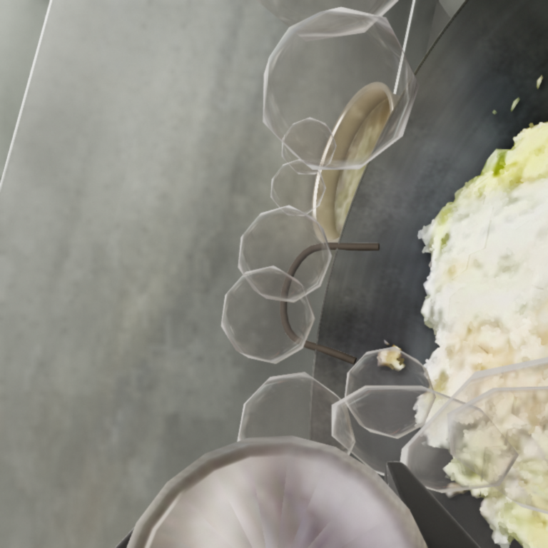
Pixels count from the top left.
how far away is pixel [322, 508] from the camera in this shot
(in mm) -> 61
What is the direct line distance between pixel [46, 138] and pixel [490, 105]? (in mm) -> 512
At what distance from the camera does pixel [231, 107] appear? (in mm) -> 778
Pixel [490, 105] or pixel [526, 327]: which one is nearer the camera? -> pixel [526, 327]
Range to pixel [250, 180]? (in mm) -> 782
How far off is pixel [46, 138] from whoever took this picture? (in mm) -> 711
